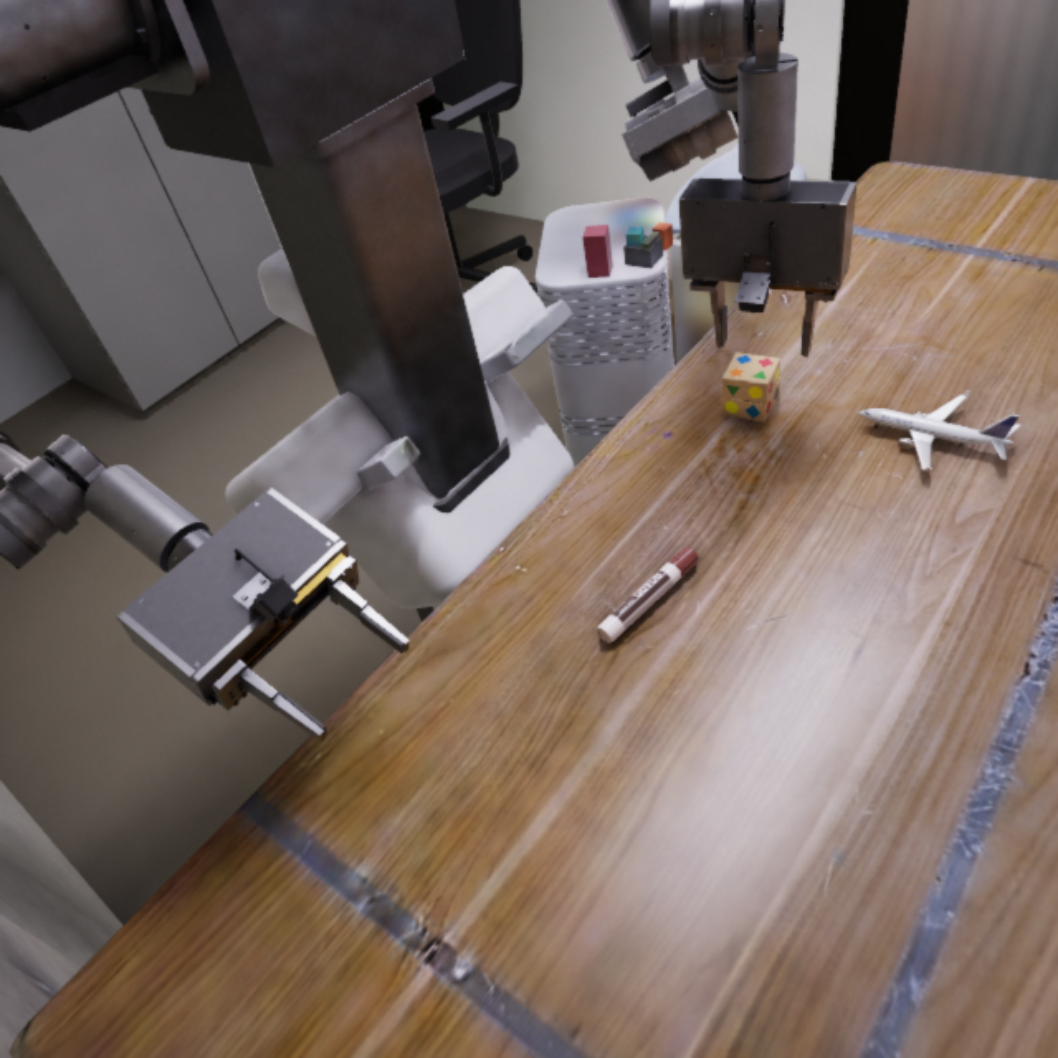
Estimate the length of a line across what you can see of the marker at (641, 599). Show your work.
Physical size ≈ 9.8 cm
Edge pixels: (601, 637), (677, 567)
Size in pixels = √((677 - 601)² + (637 - 567)²) = 103 px
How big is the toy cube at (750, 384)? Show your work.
Physical size ≈ 6.8 cm
Edge pixels: (746, 418), (755, 355)
Size in pixels = √((755 - 746)² + (418 - 355)²) = 64 px
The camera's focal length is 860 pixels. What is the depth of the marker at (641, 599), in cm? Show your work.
Distance = focal length · physical size / size in pixels = 860 · 9.8 / 103 = 81.8 cm
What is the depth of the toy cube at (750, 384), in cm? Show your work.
Distance = focal length · physical size / size in pixels = 860 · 6.8 / 64 = 91.4 cm
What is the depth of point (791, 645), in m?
0.733
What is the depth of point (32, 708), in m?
1.998
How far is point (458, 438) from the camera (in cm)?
113.0
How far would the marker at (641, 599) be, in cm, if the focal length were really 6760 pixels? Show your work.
Distance = focal length · physical size / size in pixels = 6760 · 9.8 / 103 = 643.2 cm
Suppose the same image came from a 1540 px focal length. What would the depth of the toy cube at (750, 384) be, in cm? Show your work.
Distance = focal length · physical size / size in pixels = 1540 · 6.8 / 64 = 163.6 cm
